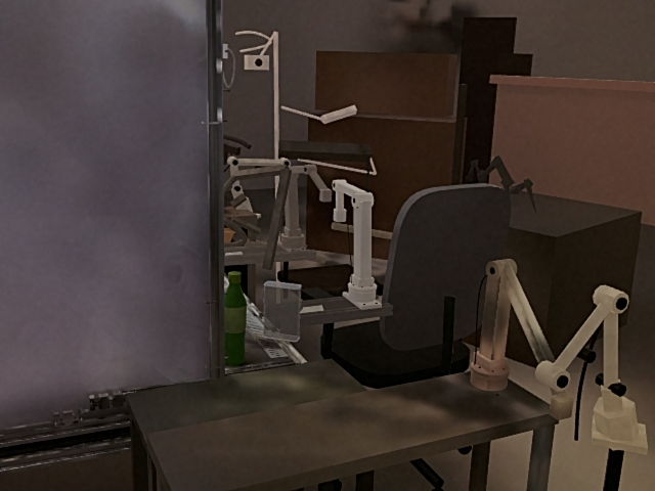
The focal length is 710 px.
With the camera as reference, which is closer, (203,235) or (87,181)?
(87,181)

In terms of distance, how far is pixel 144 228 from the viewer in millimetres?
1525

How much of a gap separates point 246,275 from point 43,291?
198.5cm

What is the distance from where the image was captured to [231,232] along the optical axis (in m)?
3.164

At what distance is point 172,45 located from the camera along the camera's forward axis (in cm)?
144.8

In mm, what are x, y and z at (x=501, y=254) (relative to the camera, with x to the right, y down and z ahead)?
(587, 29, 2396)

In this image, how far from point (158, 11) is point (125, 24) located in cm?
7.0

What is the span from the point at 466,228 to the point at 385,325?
402 millimetres

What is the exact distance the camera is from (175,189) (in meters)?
1.529

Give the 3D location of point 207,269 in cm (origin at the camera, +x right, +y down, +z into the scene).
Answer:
(-27.1, 5.4, 160.5)

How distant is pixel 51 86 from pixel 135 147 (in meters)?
0.197

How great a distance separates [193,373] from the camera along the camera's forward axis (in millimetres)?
1660

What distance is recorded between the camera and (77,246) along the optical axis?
1.480 metres

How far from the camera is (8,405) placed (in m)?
1.509

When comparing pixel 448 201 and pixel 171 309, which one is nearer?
pixel 171 309

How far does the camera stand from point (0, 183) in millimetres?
1392

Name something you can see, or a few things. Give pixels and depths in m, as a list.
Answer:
- clear box (280, 308): 1.872 m

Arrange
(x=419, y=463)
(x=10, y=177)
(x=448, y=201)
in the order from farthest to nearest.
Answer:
(x=419, y=463) → (x=448, y=201) → (x=10, y=177)
